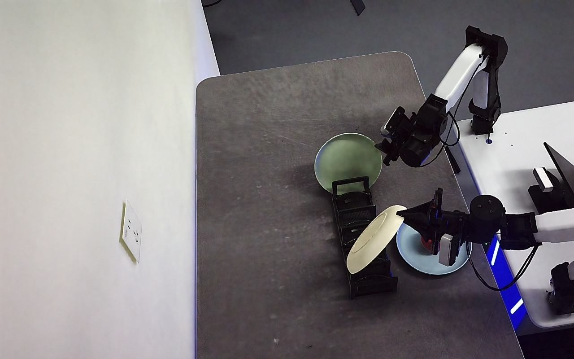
What's the 3D distance point x=206, y=107 to the laptop seen at x=559, y=161 (metres)? Use a full sentence.
The straight-line distance between point x=206, y=107 and the laptop seen at x=559, y=161 is 1.10m.
How far back from the lens is point x=206, y=107 (metres)? Answer in a sentence.
The distance between the camera and point x=206, y=107 comes out to 1.86m.
For the cream plate seen at x=368, y=238 and point x=15, y=110, which is farther from the camera? Use a full sentence.
Of the cream plate seen at x=368, y=238 and point x=15, y=110, the one farther from the camera is the cream plate seen at x=368, y=238.
Give the depth of the laptop seen at x=559, y=161 relative to the camera. (Unit: metres) Use a full sentence.
The laptop seen at x=559, y=161 has a depth from the camera of 1.43m.
